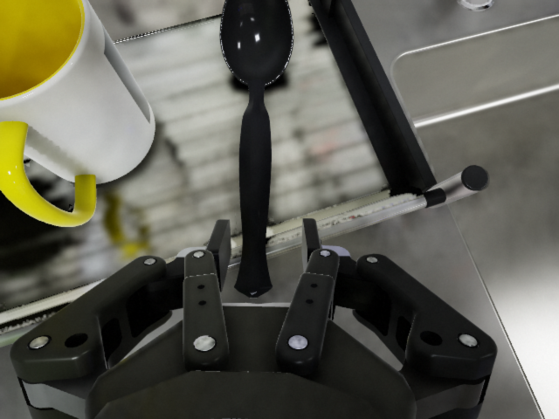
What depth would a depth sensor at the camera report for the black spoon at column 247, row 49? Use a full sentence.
From the lens, the black spoon at column 247, row 49 is about 27.6 centimetres away.

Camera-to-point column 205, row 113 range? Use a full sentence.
The estimated depth of point column 205, row 113 from the camera is 27.1 centimetres.

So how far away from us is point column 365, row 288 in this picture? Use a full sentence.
Measured from the camera, point column 365, row 288 is 14.1 centimetres away.

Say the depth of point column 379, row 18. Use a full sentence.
Point column 379, row 18 has a depth from the camera of 35.8 centimetres.

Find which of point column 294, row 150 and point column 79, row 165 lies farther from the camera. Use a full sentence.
Of point column 294, row 150 and point column 79, row 165, the one sitting further away is point column 294, row 150.

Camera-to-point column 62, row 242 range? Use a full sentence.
In camera coordinates, point column 62, row 242 has a depth of 24.3 centimetres.

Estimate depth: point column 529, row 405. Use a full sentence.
Measured from the camera, point column 529, row 405 is 26.4 centimetres away.

